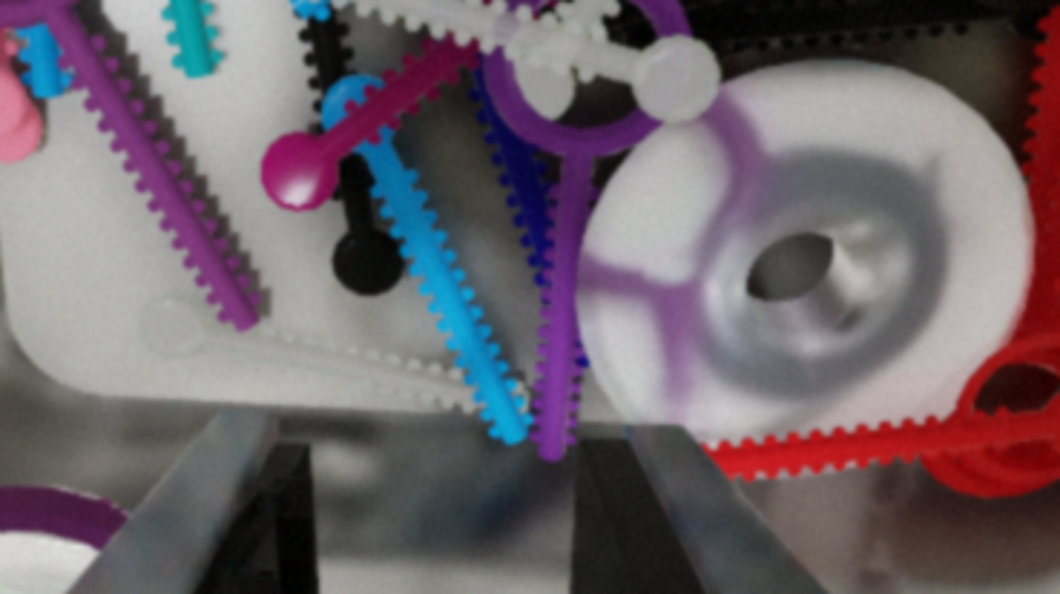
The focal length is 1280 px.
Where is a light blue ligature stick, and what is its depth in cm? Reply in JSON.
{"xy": [432, 262], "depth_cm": 18.5}
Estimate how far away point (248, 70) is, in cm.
18.0
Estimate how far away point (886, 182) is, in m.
0.17
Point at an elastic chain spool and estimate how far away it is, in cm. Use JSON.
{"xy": [771, 116], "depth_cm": 16.8}
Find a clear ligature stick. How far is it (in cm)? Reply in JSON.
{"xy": [679, 84], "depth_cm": 16.1}
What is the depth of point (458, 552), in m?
0.19
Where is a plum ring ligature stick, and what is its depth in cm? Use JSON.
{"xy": [153, 165], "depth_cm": 17.9}
